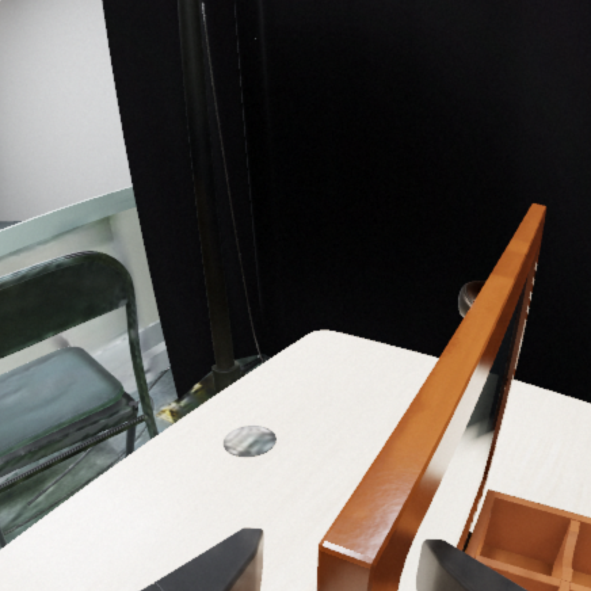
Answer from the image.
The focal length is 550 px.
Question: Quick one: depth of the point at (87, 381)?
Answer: 1086mm

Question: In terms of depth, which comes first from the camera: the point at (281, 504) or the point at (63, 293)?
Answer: the point at (281, 504)

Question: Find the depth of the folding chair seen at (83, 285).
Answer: 905mm

